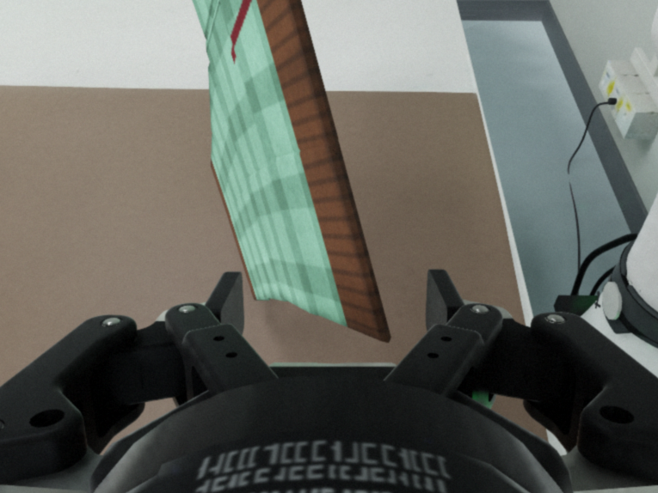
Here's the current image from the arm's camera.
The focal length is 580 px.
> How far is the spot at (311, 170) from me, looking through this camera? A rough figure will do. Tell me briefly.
Around 0.22 m.
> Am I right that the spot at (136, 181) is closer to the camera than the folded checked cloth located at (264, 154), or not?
No
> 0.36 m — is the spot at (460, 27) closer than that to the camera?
No
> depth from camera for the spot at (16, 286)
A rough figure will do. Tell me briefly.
Roughly 0.55 m.
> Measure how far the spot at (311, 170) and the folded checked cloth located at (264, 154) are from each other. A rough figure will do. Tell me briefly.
Somewhere around 0.06 m.
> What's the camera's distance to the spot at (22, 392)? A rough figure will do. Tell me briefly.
Looks like 0.12 m.
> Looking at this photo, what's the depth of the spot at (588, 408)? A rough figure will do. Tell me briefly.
0.11 m.
